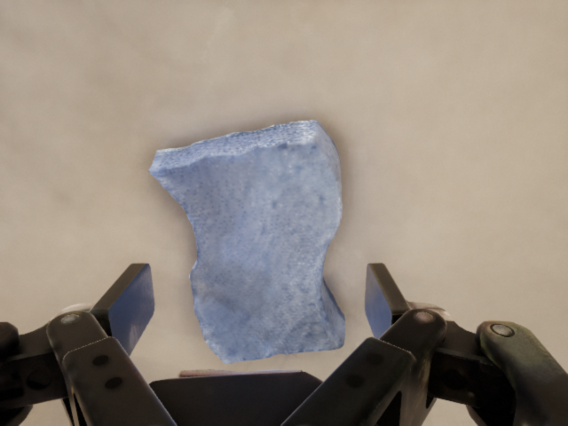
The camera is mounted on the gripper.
The z-distance from the camera to the surface at column 288, row 138 is 0.14 m.
Of the surface at column 31, row 151 and the surface at column 85, row 279, nearest the camera position is the surface at column 31, row 151.
In this image, the depth of the surface at column 14, row 50 is roughly 0.14 m.
When the surface at column 342, row 299 and the blue sponge seen at column 265, row 224 are compared by distance to the camera, the closer is the blue sponge seen at column 265, row 224.
The camera depth at the surface at column 201, row 173 is 0.15 m.
The camera sees the surface at column 319, row 319 at a depth of 0.18 m.
The direct distance between the surface at column 85, row 279 and the blue sponge seen at column 265, row 224 works out to 0.10 m.
